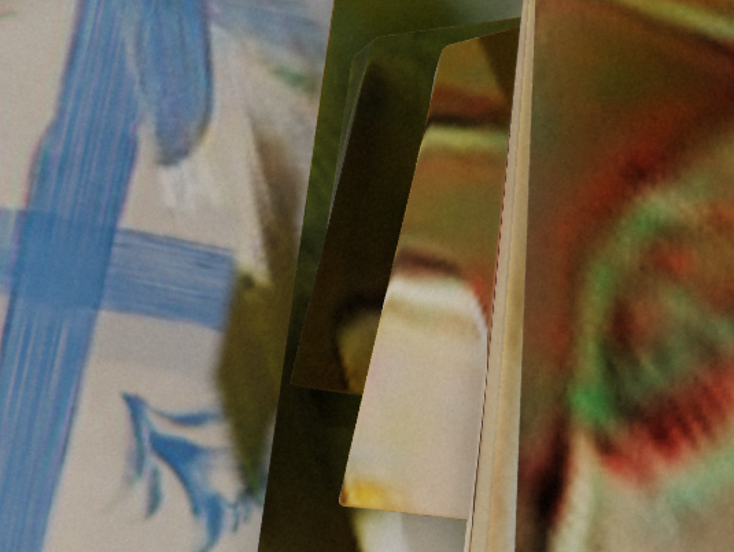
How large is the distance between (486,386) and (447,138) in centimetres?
7.6

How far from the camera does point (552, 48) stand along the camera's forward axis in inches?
47.59

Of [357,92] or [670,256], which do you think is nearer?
[670,256]

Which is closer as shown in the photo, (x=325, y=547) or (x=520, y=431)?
(x=520, y=431)

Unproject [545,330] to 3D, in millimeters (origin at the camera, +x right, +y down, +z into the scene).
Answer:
(50, 15, 1196)

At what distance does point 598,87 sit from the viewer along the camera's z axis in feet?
3.962

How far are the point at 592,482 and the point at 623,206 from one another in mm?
79

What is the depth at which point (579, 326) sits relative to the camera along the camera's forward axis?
1.197m

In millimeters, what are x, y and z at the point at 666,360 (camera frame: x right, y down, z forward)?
(84, 24, 1196)

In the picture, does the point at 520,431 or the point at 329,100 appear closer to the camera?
the point at 520,431

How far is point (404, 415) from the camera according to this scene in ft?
4.046

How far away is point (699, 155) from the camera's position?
120.6cm

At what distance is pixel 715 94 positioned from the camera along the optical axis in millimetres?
1210

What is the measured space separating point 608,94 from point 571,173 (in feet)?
0.084

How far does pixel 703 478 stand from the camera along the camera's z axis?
46.92 inches

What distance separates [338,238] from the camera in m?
1.268

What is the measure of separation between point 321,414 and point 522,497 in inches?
4.62

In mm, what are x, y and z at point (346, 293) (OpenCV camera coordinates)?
(-6, 5, 1266)

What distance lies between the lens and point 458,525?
128.7 centimetres

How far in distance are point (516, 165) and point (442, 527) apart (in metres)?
0.133
